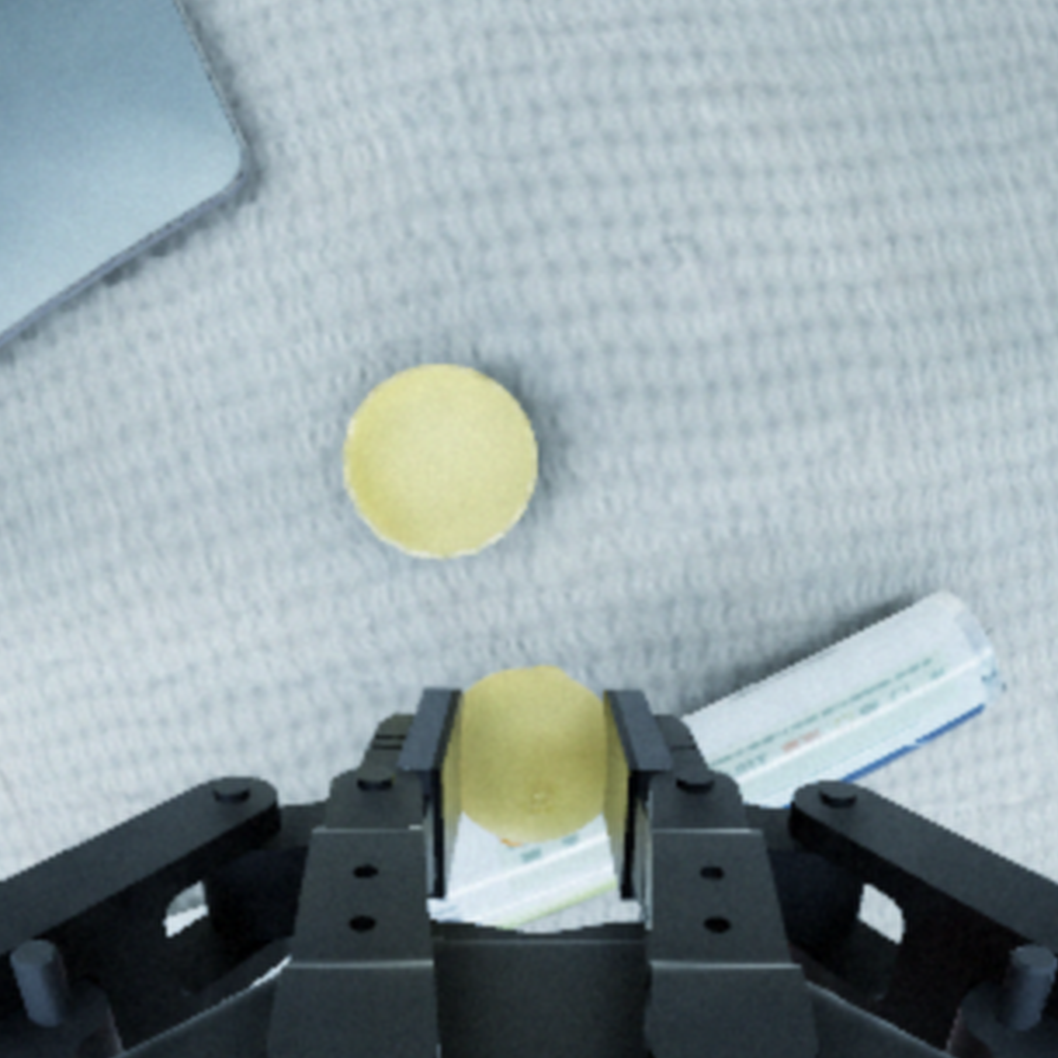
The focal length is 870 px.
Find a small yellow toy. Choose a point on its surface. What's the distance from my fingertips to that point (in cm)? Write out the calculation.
Where the fingertips would meet: at (532, 754), depth ≈ 14.8 cm
Small yellow toy: at (542, 754), depth ≈ 13.8 cm
Forward = object depth − fingertip depth = 13.8 − 14.8 = -1.0 cm
Right of the fingertips ≈ 0.1 cm
Down from the fingertips ≈ -0.3 cm
Distance = √(forward² + right² + down²) = √((-1.0)² + 0.1² + (-0.3)²) = 1.0 cm
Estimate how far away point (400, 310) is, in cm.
22.1
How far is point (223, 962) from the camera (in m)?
0.096
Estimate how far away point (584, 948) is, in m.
0.076
